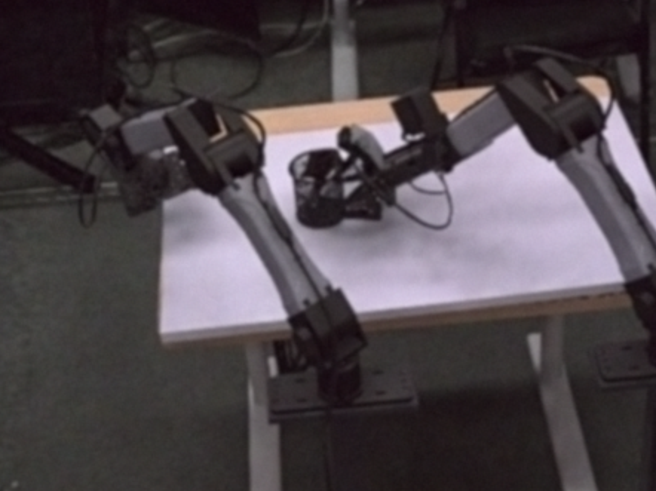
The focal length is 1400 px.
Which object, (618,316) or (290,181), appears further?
(618,316)

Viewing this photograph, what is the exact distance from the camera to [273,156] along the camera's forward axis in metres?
2.431

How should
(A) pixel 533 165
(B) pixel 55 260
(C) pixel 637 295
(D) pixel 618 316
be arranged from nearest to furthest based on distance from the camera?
(C) pixel 637 295 → (A) pixel 533 165 → (D) pixel 618 316 → (B) pixel 55 260

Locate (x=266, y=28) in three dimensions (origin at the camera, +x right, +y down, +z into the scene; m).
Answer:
(-0.178, -0.624, 4.027)

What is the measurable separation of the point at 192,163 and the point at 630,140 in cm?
85.4

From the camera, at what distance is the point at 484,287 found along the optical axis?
2117 mm

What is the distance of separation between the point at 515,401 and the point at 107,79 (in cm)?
153.9

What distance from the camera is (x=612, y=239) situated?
1910 millimetres

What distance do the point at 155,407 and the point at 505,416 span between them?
2.336 ft

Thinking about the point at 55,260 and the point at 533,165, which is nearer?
the point at 533,165

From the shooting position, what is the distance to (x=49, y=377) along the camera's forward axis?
9.707ft

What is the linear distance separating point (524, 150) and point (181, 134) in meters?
0.738

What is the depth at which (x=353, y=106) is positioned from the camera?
2573 millimetres

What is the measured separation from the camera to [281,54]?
3.911m

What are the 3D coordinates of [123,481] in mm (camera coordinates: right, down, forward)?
(-399, 462, 2712)

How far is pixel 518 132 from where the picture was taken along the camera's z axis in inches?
95.47

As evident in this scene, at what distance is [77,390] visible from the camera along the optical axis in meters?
2.920
